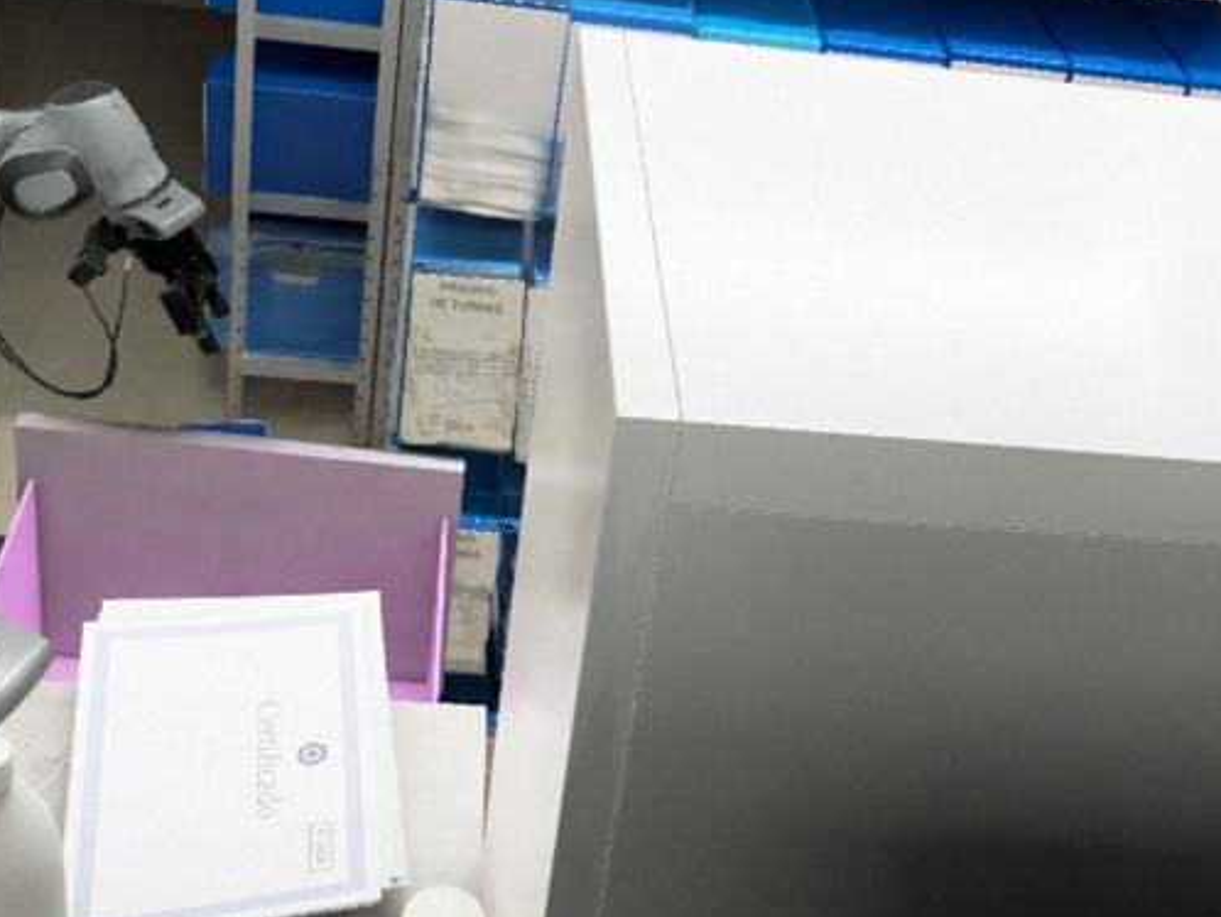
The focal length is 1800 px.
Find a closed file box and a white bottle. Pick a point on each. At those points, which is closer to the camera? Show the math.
Closed file box: at (459, 278), depth: about 201.0 cm
White bottle: at (13, 905), depth: about 99.0 cm
Comparison: 99.0 < 201.0
Closer: white bottle
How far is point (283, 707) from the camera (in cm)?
134.9
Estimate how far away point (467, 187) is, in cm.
195.5
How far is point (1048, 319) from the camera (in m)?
0.79
